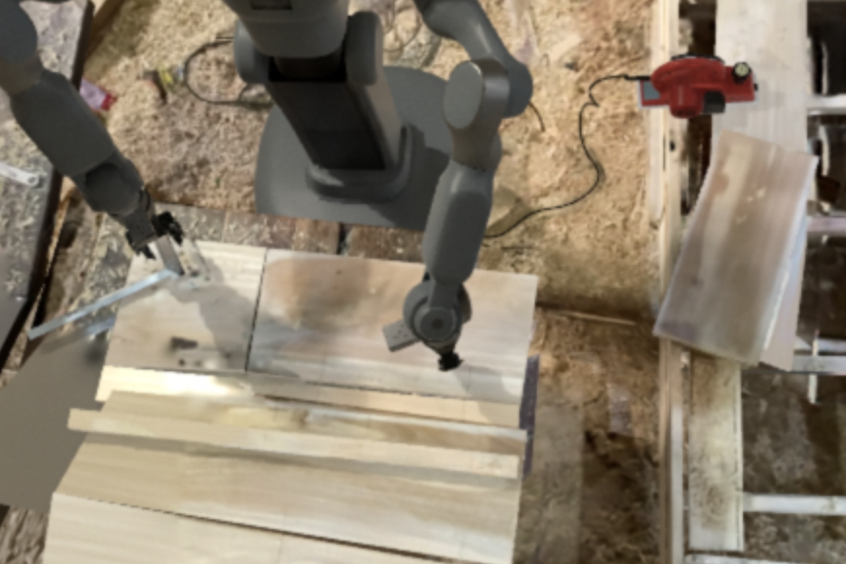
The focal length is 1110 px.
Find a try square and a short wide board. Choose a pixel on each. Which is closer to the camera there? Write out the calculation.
Try square: at (166, 251), depth ≈ 214.7 cm
Short wide board: at (749, 253), depth ≈ 244.1 cm
Compare the depths: 214.7 < 244.1
Closer: try square
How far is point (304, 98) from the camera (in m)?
2.222
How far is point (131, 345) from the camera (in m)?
2.110
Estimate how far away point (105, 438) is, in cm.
203.6
